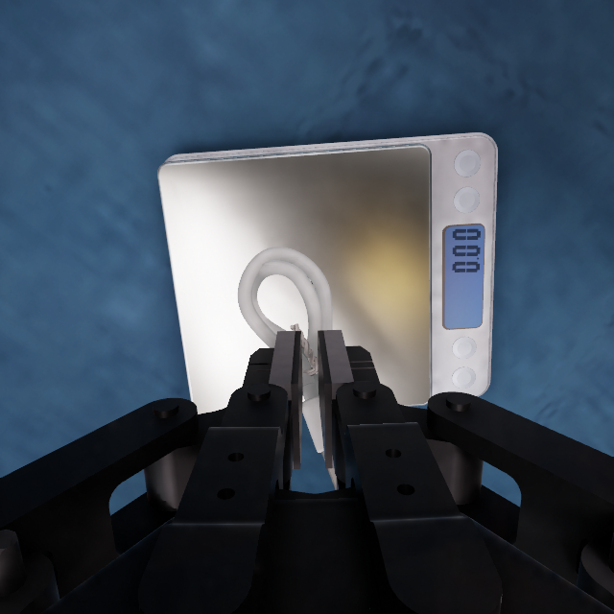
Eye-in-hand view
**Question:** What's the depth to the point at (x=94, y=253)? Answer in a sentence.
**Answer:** From the viewpoint of this photo, the point at (x=94, y=253) is 22.1 centimetres away.

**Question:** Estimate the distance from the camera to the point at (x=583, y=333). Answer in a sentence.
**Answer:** Seen from the camera, the point at (x=583, y=333) lies at a depth of 23.0 centimetres.

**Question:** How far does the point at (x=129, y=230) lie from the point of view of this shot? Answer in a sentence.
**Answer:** The point at (x=129, y=230) appears at a camera distance of 21.8 centimetres.

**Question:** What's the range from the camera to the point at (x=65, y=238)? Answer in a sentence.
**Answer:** The distance from the camera to the point at (x=65, y=238) is 21.9 centimetres.

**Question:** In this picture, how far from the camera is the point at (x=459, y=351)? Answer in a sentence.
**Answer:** The point at (x=459, y=351) appears at a camera distance of 22.0 centimetres.

